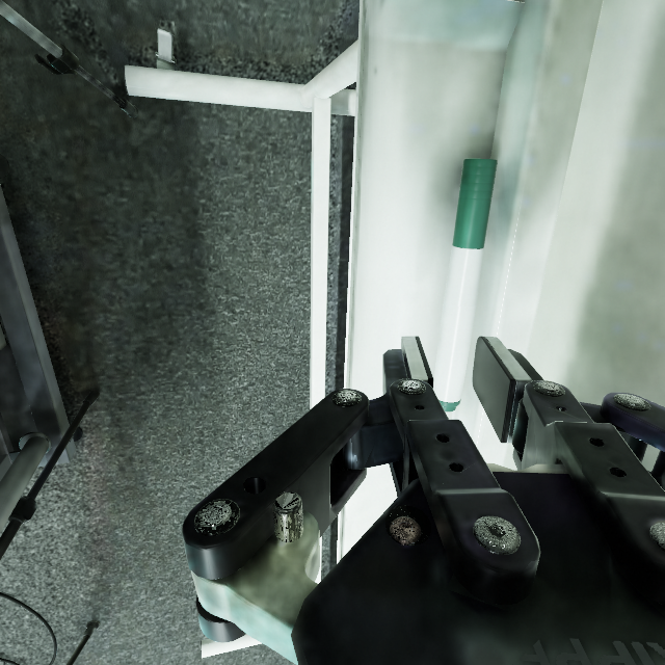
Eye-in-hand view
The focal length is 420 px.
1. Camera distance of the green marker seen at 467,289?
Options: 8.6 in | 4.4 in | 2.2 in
8.6 in
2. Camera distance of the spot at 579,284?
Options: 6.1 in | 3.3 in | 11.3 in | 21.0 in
21.0 in
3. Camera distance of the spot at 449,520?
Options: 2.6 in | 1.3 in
2.6 in
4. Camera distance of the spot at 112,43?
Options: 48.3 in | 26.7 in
26.7 in
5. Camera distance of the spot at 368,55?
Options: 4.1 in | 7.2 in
7.2 in
